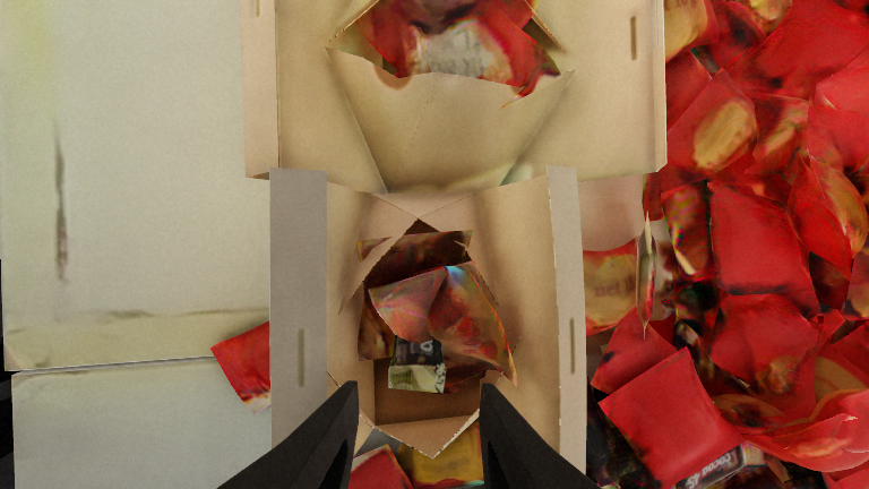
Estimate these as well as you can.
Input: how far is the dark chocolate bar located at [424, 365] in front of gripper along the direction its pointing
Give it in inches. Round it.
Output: 2
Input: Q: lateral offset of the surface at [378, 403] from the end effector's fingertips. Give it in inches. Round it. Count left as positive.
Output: 1
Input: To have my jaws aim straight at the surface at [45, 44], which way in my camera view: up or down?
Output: up
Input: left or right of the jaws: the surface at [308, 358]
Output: left
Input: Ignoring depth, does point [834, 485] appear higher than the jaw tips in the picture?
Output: no
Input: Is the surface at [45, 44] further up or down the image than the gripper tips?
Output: up
